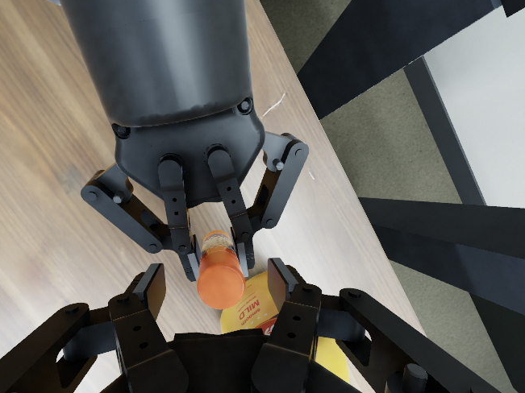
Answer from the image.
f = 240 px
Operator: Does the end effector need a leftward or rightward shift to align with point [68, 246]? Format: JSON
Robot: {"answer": "left"}
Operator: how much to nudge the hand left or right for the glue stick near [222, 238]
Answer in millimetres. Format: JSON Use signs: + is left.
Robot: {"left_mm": -6}
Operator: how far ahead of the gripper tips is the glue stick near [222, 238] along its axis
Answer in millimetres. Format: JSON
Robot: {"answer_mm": 47}
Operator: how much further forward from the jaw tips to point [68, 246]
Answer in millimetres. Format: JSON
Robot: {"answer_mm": 127}
